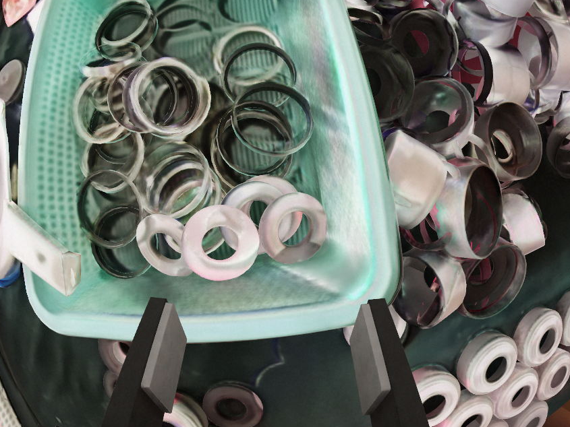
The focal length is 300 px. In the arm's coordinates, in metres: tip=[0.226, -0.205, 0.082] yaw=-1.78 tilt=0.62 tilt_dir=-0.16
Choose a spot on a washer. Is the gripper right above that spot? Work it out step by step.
Washer: pixel (270, 245)
Going straight down, the gripper lands at: (276, 274)
Offset right in the picture ~ -0.005 m
Offset up in the picture ~ 0.022 m
Picture right, in the arm's axes = (cos(yaw), sin(yaw)) = (cos(-1.78), sin(-1.78)) = (-0.208, -0.978)
Picture up, in the arm's axes = (-sin(yaw), cos(yaw)) = (0.978, -0.208)
Move = offset right * picture right + offset up * picture up = -0.005 * (-0.208, -0.978) + 0.022 * (0.978, -0.208) = (0.023, 0.000) m
New position = tip + move = (0.226, -0.205) + (0.023, 0.000) = (0.249, -0.205) m
Length of the move = sqrt(0.023**2 + 0.000**2) = 0.023 m
Lined up (within 0.02 m)? 0.023 >= 0.02, so no
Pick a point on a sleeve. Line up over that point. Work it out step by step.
Sleeve: pixel (544, 322)
Going straight down, the gripper lands at: (276, 274)
Offset right in the picture ~ 0.282 m
Offset up in the picture ~ -0.083 m
Picture right, in the arm's axes = (cos(yaw), sin(yaw)) = (cos(-1.78), sin(-1.78)) = (-0.208, -0.978)
Picture up, in the arm's axes = (-sin(yaw), cos(yaw)) = (0.978, -0.208)
Move = offset right * picture right + offset up * picture up = 0.282 * (-0.208, -0.978) + (-0.083) * (0.978, -0.208) = (-0.140, -0.259) m
New position = tip + move = (0.226, -0.205) + (-0.140, -0.259) = (0.086, -0.464) m
Length of the move = sqrt((-0.140)**2 + (-0.259)**2) = 0.294 m
Lined up already (within 0.02 m)? 0.294 >= 0.02, so no
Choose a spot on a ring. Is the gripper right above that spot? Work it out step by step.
Ring: pixel (109, 129)
Going straight down, the gripper lands at: (276, 274)
Offset right in the picture ~ -0.156 m
Offset up in the picture ~ 0.121 m
Picture right, in the arm's axes = (cos(yaw), sin(yaw)) = (cos(-1.78), sin(-1.78)) = (-0.208, -0.978)
Picture up, in the arm's axes = (-sin(yaw), cos(yaw)) = (0.978, -0.208)
Move = offset right * picture right + offset up * picture up = -0.156 * (-0.208, -0.978) + 0.121 * (0.978, -0.208) = (0.151, 0.127) m
New position = tip + move = (0.226, -0.205) + (0.151, 0.127) = (0.377, -0.078) m
Length of the move = sqrt(0.151**2 + 0.127**2) = 0.197 m
Lined up (within 0.02 m)? 0.197 >= 0.02, so no
